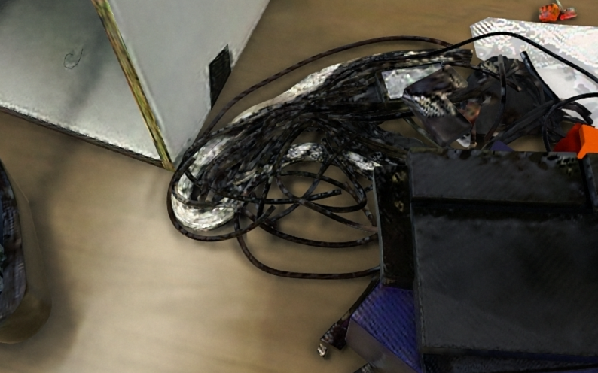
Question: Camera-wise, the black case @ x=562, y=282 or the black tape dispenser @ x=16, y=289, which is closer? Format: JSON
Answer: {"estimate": "black case"}

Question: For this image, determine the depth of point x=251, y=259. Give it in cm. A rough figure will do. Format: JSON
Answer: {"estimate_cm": 49}

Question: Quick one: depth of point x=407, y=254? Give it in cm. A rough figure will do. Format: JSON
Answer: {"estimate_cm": 38}

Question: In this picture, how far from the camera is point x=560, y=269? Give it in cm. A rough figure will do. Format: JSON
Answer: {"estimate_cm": 37}

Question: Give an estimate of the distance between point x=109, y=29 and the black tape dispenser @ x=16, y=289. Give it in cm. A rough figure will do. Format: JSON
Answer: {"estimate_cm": 21}

